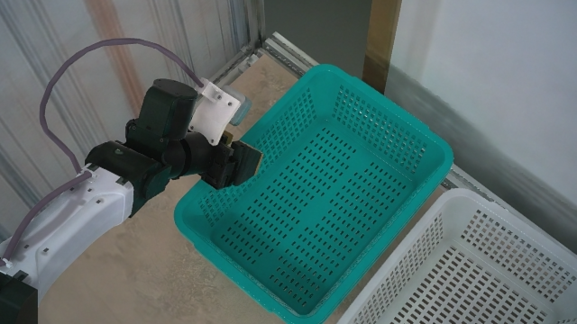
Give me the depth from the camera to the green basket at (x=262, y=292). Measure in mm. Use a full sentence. The green basket at (x=262, y=292) lies at roughly 982 millimetres from the camera.
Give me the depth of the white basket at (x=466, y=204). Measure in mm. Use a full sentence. The white basket at (x=466, y=204) lies at roughly 1064 millimetres from the camera.
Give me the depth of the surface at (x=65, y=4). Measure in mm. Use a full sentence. The surface at (x=65, y=4) lies at roughly 935 millimetres from the camera.
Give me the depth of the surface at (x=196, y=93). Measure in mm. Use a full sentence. The surface at (x=196, y=93) lies at roughly 911 millimetres from the camera.
